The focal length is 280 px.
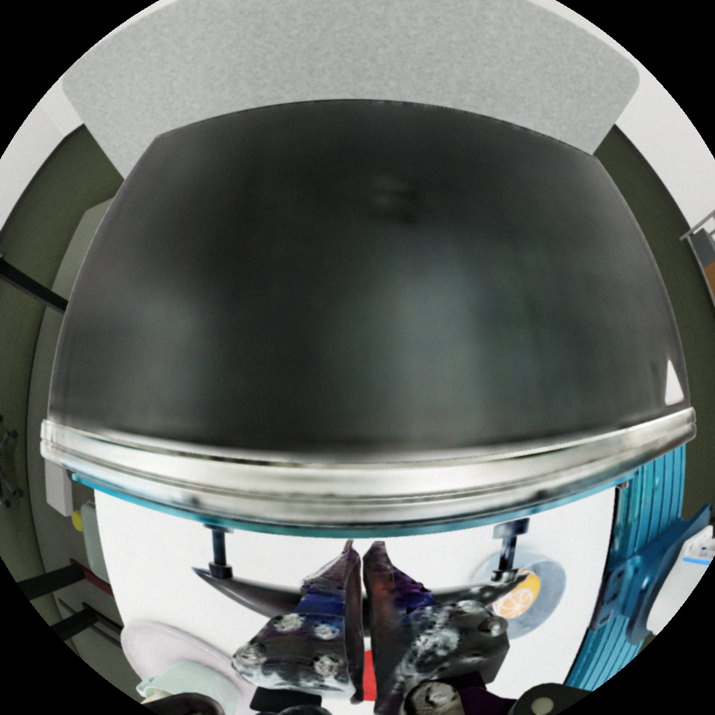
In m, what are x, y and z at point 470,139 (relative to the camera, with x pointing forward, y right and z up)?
(0.121, 0.067, 0.128)

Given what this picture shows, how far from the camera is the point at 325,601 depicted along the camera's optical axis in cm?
5.9

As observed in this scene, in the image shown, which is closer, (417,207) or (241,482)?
(241,482)

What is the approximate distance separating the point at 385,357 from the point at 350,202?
0.067 m

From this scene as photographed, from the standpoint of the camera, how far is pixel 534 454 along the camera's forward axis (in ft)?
0.259

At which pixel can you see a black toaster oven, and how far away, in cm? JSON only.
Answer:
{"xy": [215, 328], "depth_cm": 8.9}

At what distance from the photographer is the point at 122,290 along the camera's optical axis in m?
0.093

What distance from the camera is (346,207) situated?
103 mm

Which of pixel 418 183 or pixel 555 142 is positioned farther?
pixel 555 142

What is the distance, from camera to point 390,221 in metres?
0.101

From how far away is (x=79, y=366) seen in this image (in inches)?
3.31

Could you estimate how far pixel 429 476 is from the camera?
0.254 ft

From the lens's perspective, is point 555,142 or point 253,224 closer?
point 253,224

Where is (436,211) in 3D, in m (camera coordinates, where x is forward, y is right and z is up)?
(0.103, 0.033, 0.060)

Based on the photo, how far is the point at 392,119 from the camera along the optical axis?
124 millimetres

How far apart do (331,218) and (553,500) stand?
0.145m

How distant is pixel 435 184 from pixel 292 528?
150mm

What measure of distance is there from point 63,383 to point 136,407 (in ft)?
0.196
